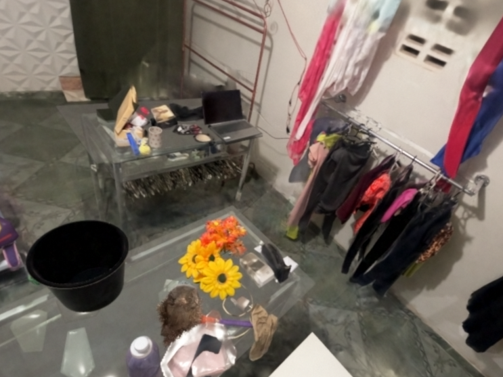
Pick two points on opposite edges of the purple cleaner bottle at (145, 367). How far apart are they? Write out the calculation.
Real size ≈ 8.3 cm
Edges: (127, 370), (160, 366)
Size in pixels = √((160 − 127)² + (370 − 366)²) = 33 px
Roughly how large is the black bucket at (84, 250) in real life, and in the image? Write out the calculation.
Real size ≈ 27.5 cm
Edges: (69, 309), (82, 220)
Size in pixels = √((82 − 69)² + (309 − 220)²) = 90 px
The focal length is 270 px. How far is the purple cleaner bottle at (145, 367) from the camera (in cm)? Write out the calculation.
Depth = focal length × real size ÷ size in pixels = 270 × 8.3 ÷ 33 = 67.9 cm
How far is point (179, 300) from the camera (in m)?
0.915
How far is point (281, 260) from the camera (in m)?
1.203
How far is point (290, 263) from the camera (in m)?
1.261
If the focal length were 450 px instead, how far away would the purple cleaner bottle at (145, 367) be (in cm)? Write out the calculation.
Depth = focal length × real size ÷ size in pixels = 450 × 8.3 ÷ 33 = 113.2 cm
